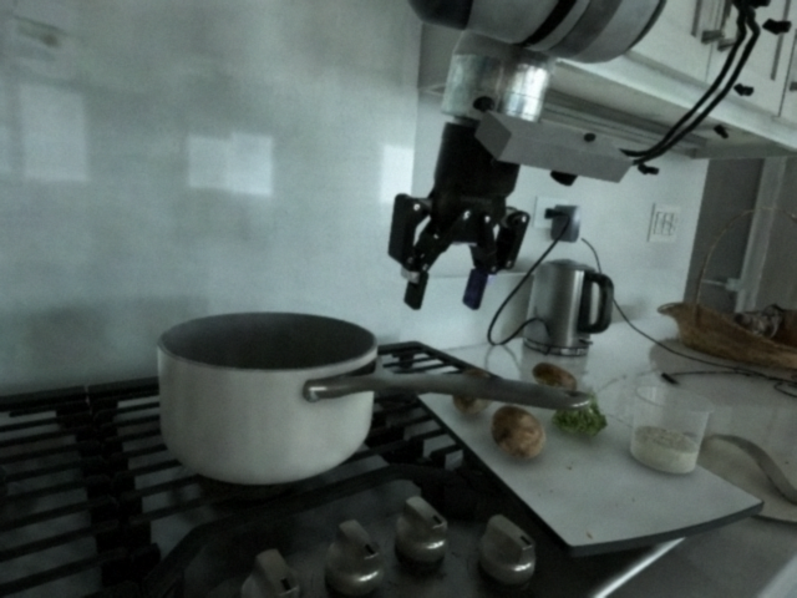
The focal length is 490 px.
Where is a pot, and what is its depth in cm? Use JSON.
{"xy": [240, 374], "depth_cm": 37.4}
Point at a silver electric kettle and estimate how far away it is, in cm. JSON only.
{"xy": [551, 303], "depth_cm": 103.0}
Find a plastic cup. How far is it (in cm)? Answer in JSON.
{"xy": [660, 442], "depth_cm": 47.1}
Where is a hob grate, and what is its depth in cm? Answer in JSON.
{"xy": [107, 399], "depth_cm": 56.4}
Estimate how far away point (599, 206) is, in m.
1.288
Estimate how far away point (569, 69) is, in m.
0.682
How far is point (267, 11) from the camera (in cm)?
68.6
